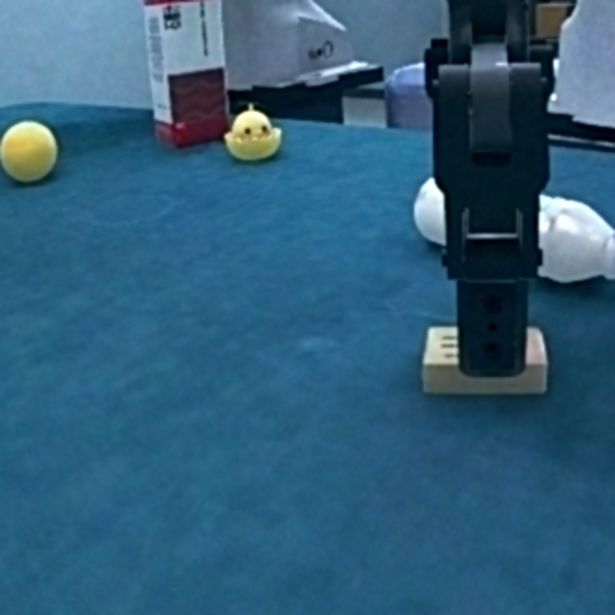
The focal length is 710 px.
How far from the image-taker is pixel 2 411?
25.9cm

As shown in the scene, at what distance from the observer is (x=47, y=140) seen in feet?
1.866

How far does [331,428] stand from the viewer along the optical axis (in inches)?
9.37

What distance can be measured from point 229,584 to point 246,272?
0.686ft

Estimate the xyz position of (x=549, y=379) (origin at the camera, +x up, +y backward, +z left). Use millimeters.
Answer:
(-28, -249, -87)

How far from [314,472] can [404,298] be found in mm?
126

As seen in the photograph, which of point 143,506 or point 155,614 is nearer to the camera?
point 155,614

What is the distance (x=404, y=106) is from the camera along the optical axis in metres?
0.834

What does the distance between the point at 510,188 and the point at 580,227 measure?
0.491 ft

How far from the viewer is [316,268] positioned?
0.363m

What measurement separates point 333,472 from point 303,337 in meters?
0.091

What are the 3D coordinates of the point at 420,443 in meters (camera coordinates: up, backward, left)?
(-0.044, -0.225, -0.036)

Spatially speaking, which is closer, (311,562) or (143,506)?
(311,562)

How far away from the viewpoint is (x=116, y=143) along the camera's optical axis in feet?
2.262

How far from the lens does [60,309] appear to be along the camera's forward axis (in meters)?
0.341

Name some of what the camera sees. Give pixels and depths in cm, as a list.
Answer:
- red bottle [190,123]: 62.9 cm
- yellow ball [28,160]: 55.9 cm

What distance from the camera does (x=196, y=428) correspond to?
0.244 metres
